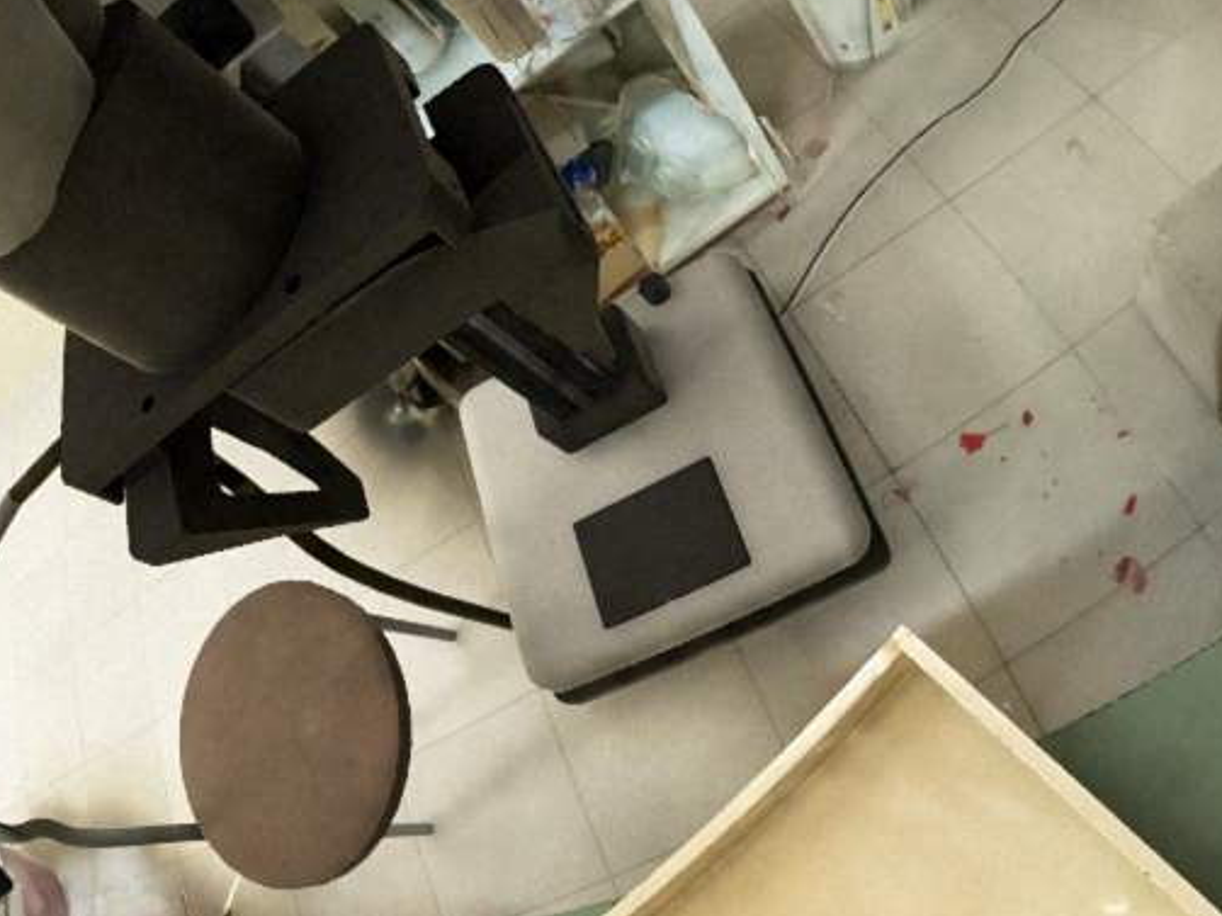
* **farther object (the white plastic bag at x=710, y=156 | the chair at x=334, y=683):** The white plastic bag.
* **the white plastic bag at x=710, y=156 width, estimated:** 8.5 in.
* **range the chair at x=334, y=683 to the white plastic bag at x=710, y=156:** 35.3 in.
